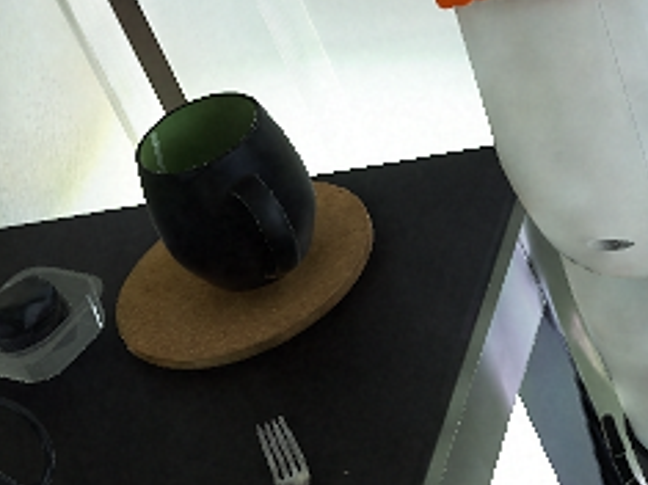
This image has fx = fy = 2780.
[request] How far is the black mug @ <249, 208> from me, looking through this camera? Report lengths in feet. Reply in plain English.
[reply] Seen from the camera, the black mug @ <249, 208> lies at a depth of 5.7 feet.
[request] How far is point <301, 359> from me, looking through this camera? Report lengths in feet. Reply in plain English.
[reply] Seen from the camera, point <301, 359> lies at a depth of 5.8 feet.
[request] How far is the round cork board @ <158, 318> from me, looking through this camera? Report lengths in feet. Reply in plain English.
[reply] Seen from the camera, the round cork board @ <158, 318> lies at a depth of 6.0 feet.
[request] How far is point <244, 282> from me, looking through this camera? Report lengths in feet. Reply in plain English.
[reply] Seen from the camera, point <244, 282> lies at a depth of 5.9 feet.
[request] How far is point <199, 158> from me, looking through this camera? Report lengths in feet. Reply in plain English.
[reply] Seen from the camera, point <199, 158> lies at a depth of 6.1 feet.
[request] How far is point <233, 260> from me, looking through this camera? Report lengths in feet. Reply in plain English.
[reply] Seen from the camera, point <233, 260> lies at a depth of 5.9 feet.
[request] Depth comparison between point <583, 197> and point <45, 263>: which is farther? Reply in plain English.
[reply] Looking at point <583, 197> and point <45, 263>, the one further back is point <45, 263>.
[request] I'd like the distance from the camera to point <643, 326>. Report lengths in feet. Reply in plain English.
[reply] The distance from the camera to point <643, 326> comes out to 3.9 feet.
